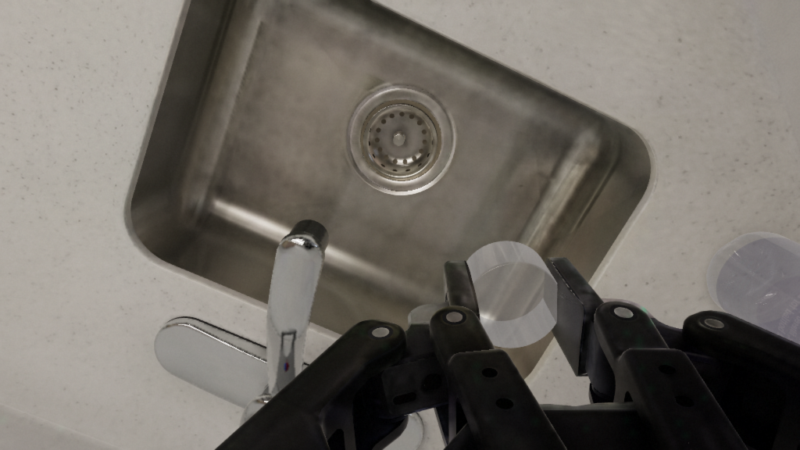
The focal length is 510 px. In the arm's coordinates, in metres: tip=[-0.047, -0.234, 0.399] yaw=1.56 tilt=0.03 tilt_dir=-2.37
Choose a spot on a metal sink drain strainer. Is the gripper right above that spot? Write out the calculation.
Metal sink drain strainer: at (398, 133)
Spot straight below the gripper: (444, 131)
Offset right in the picture ~ -0.049 m
Offset up in the picture ~ -0.003 m
Picture right, in the arm's axes = (cos(yaw), sin(yaw)) = (cos(1.56), sin(1.56)) = (0.011, 1.000)
Picture up, in the arm's axes = (-sin(yaw), cos(yaw)) = (-1.000, 0.011)
Move = offset right * picture right + offset up * picture up = -0.049 * (0.011, 1.000) + (-0.003) * (-1.000, 0.011) = (0.002, -0.049) m
Goal = tip + move = (-0.047, -0.234) + (0.002, -0.049) = (-0.045, -0.283) m
Length of the move = sqrt(0.002**2 + (-0.049)**2) = 0.049 m
Lined up (within 0.02 m)? 0.049 >= 0.02, so no
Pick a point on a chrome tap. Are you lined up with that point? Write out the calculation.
Chrome tap: at (299, 281)
Spot straight below the gripper: (444, 131)
Offset right in the picture ~ -0.092 m
Offset up in the picture ~ -0.037 m
Picture right, in the arm's axes = (cos(yaw), sin(yaw)) = (cos(1.56), sin(1.56)) = (0.011, 1.000)
Picture up, in the arm's axes = (-sin(yaw), cos(yaw)) = (-1.000, 0.011)
Move = offset right * picture right + offset up * picture up = -0.092 * (0.011, 1.000) + (-0.037) * (-1.000, 0.011) = (0.036, -0.092) m
Goal = tip + move = (-0.047, -0.234) + (0.036, -0.092) = (-0.011, -0.326) m
Length of the move = sqrt(0.036**2 + (-0.092)**2) = 0.099 m
Lined up (within 0.02 m)? 0.099 >= 0.02, so no
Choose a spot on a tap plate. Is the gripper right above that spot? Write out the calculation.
Tap plate: at (183, 338)
Spot straight below the gripper: (444, 131)
Offset right in the picture ~ -0.234 m
Offset up in the picture ~ -0.149 m
Picture right, in the arm's axes = (cos(yaw), sin(yaw)) = (cos(1.56), sin(1.56)) = (0.011, 1.000)
Picture up, in the arm's axes = (-sin(yaw), cos(yaw)) = (-1.000, 0.011)
Move = offset right * picture right + offset up * picture up = -0.234 * (0.011, 1.000) + (-0.149) * (-1.000, 0.011) = (0.146, -0.236) m
Goal = tip + move = (-0.047, -0.234) + (0.146, -0.236) = (0.099, -0.470) m
Length of the move = sqrt(0.146**2 + (-0.236)**2) = 0.278 m
Lined up (within 0.02 m)? 0.278 >= 0.02, so no
